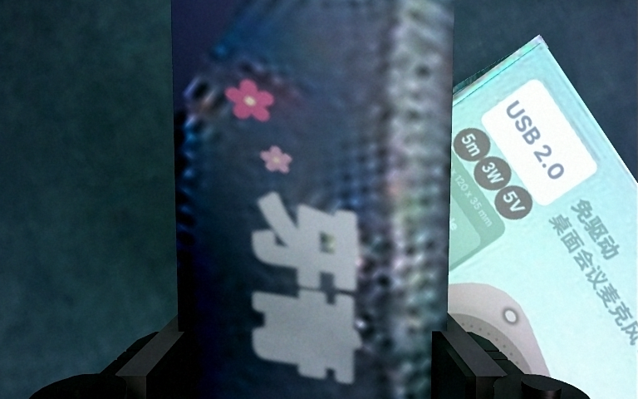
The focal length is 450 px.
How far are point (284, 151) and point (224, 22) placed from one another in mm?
26

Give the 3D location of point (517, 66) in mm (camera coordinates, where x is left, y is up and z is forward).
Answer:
(-73, 49, 165)

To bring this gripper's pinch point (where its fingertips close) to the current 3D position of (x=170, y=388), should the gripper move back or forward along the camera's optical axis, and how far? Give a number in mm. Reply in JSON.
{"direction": "back", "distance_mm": 27}

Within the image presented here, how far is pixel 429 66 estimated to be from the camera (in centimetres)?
8.5

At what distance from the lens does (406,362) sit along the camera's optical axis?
89 mm

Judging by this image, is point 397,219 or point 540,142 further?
point 540,142

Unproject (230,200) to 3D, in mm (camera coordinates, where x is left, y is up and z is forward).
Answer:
(17, 0, 87)

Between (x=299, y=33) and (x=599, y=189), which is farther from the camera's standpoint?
(x=599, y=189)

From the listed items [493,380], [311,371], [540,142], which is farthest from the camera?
[540,142]

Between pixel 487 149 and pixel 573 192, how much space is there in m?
0.037

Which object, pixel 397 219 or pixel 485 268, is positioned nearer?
pixel 397 219

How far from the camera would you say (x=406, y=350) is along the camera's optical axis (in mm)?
89

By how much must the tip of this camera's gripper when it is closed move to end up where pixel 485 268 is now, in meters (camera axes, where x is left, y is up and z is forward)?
(-0.064, 0.010, 0.069)

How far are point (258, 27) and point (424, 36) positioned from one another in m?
0.031

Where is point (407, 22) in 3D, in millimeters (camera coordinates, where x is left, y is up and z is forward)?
(-17, 33, 85)

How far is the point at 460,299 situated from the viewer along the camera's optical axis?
0.565 feet

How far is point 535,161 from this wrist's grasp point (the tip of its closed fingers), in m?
0.117

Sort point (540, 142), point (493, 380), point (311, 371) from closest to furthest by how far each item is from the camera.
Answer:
point (493, 380), point (311, 371), point (540, 142)

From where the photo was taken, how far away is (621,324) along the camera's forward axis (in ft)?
0.568

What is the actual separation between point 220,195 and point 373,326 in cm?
3.9

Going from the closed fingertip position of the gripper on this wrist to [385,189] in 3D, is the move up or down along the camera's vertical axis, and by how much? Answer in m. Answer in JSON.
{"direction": "up", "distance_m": 0.038}

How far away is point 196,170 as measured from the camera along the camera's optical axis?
8.6 cm

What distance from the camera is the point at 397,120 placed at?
0.282ft

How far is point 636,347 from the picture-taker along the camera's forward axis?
0.570 ft

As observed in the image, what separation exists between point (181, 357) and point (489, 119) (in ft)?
0.446

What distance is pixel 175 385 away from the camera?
78 millimetres
